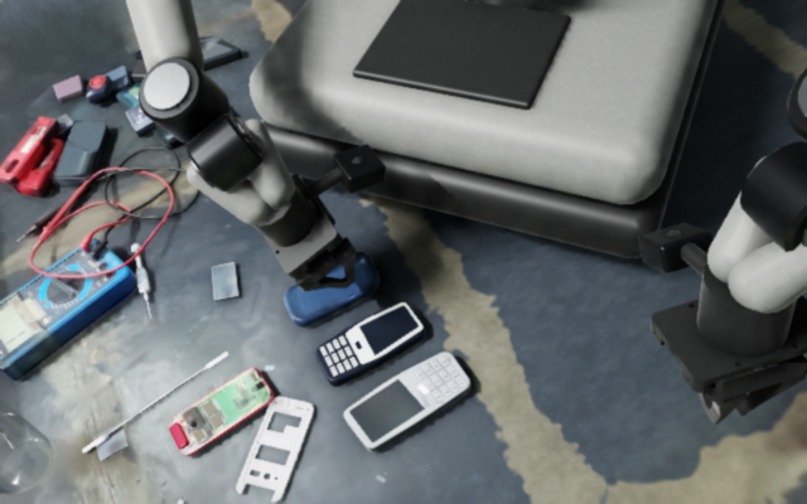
**Question:** Edge to edge, how wide is the silver candy bar phone at pixel (440, 372) (cm)? Leave out the unit.
**Answer:** 5.7

**Question:** Which has more distance from the camera: the small pinkish block at pixel (75, 91) or the red phone housing at pixel (249, 392)?
**Answer:** small pinkish block

**Question:** How long is the red phone housing at pixel (249, 392) physically (cm)? Leave out the unit.
**Answer:** 10.9

